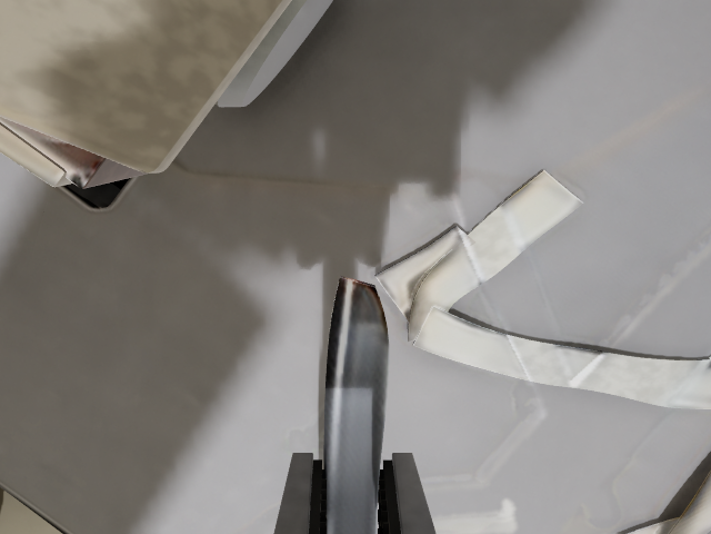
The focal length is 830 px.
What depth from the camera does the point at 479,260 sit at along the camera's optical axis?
0.276m

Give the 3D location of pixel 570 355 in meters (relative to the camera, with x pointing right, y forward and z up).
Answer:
(0.073, 0.282, -0.030)

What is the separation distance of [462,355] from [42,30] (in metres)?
0.187

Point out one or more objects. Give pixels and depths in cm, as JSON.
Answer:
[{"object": "metal tweezers", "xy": [357, 471], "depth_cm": 17.4}]

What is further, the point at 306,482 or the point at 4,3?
the point at 306,482

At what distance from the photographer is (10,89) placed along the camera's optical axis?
129 millimetres

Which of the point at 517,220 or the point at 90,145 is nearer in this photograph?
the point at 90,145

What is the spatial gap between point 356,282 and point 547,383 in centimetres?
14.0

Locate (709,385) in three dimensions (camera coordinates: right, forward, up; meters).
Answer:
(0.121, 0.286, -0.041)

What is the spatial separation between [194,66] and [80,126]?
2.5 centimetres

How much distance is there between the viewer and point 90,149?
150 millimetres

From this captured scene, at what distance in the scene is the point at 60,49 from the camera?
13.1 cm

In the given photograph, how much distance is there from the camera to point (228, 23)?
15.5cm

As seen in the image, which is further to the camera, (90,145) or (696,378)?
(696,378)

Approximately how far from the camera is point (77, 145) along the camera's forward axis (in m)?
0.147

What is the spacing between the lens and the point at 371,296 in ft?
0.545

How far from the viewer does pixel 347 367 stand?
0.554ft

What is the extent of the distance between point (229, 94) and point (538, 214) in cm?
11.6
